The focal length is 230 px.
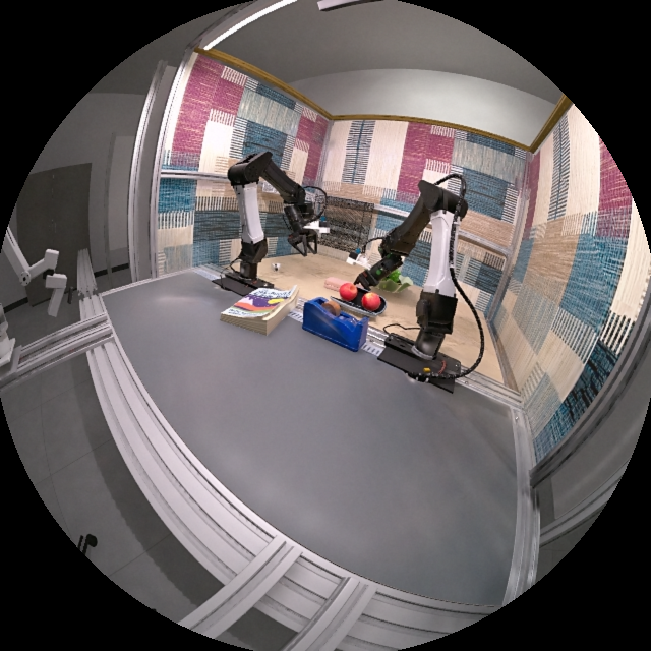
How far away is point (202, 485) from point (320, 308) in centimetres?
40.4

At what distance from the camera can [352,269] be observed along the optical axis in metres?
1.210

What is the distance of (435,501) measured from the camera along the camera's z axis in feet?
0.681

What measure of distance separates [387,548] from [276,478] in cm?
15.2

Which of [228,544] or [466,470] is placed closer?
[228,544]

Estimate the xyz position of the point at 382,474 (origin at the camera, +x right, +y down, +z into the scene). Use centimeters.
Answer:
(7.4, 19.2, 24.6)

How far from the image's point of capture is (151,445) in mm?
217

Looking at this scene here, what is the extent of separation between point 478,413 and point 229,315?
576 millimetres

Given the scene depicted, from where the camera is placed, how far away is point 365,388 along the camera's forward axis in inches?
15.59

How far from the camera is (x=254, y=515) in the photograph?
0.178 metres

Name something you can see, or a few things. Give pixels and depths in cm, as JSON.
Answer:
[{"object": "black mesh organizer", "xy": [346, 222], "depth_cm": 117.5}, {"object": "book", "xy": [271, 307], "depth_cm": 54.0}]

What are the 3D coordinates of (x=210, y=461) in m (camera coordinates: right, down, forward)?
(-0.140, 0.164, 0.220)

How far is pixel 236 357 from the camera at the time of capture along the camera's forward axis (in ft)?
1.334

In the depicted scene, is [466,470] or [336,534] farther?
[466,470]

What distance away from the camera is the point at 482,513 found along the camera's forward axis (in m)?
0.182

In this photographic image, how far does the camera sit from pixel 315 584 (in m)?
0.118

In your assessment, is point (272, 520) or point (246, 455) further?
point (246, 455)

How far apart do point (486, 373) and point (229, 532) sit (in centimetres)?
63.6
